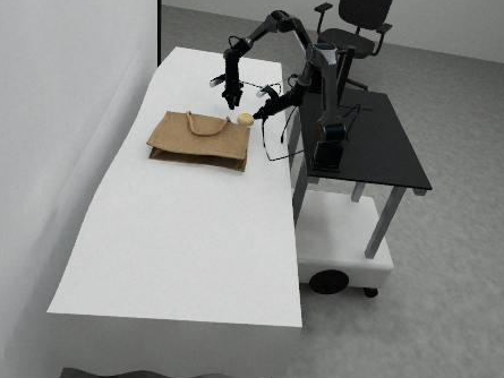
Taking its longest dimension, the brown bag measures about 0.37 meters.
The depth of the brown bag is 1.60 meters.
